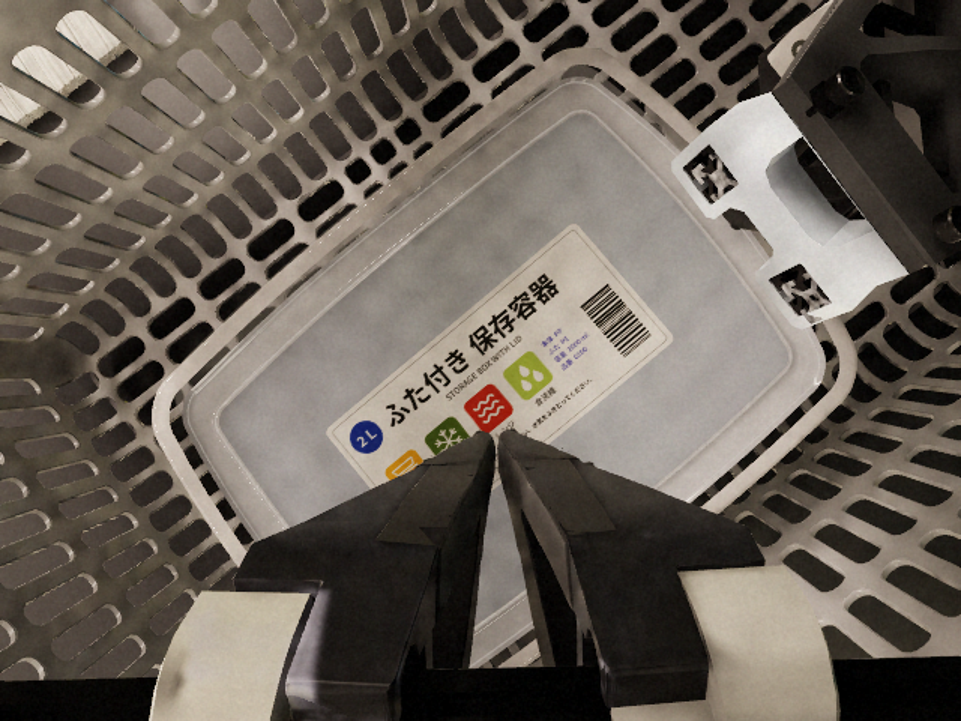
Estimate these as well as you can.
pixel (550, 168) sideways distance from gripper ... right: 0.9 inches
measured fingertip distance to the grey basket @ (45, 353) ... 10.1 inches
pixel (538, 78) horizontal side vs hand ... right
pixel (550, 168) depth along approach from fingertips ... 4.5 inches
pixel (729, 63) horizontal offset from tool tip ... right: 4.7 inches
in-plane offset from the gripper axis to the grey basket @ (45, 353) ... left: 7.7 inches, down: 2.2 inches
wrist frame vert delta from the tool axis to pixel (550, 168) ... up: 1.4 inches
